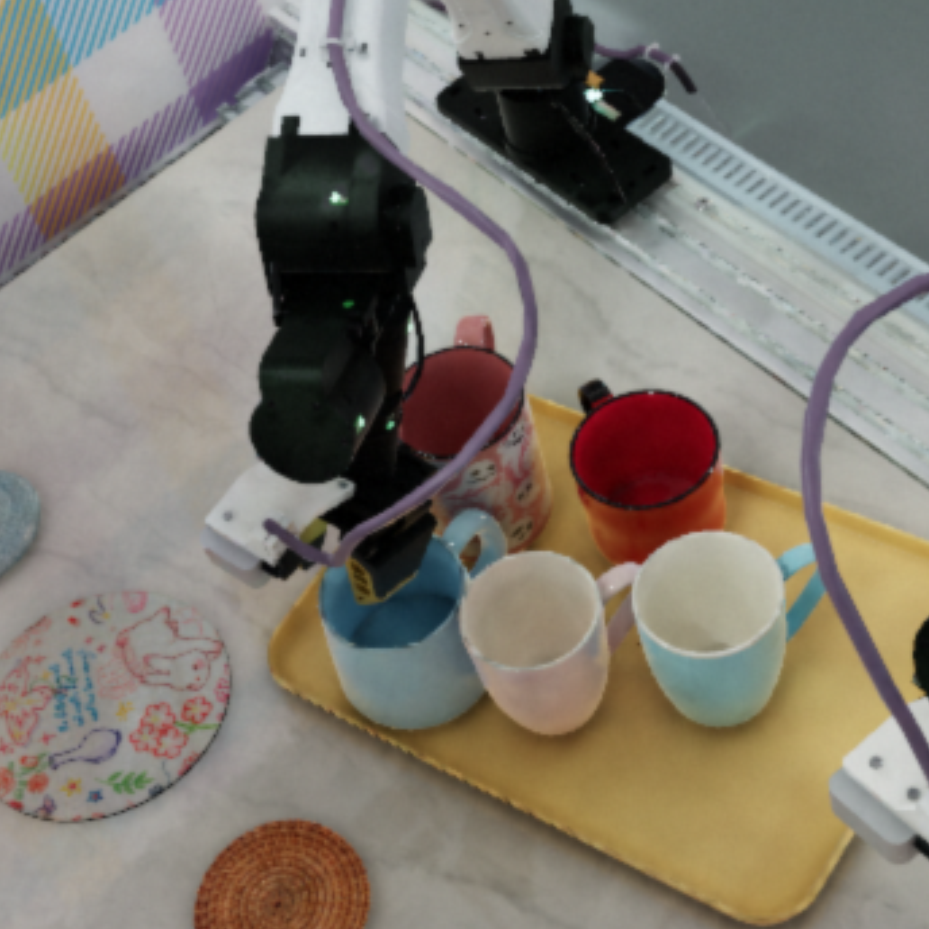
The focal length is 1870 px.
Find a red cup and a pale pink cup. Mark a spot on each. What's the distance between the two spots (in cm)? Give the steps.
Red cup: pixel (646, 492), depth ≈ 120.3 cm
Pale pink cup: pixel (514, 614), depth ≈ 113.0 cm
Gap across the image ≈ 12.3 cm
Depth gap = 120.3 - 113.0 = 7.3 cm
Distance = sqrt(gap across the image^2 + depth gap^2) = sqrt(12.3^2 + 7.3^2) = 14.3 cm
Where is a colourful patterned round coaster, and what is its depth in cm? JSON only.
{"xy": [149, 671], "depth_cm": 125.3}
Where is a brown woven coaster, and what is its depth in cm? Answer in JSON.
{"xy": [298, 897], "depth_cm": 112.3}
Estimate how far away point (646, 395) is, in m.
1.151
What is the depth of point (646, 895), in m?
1.068
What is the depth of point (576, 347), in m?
1.305
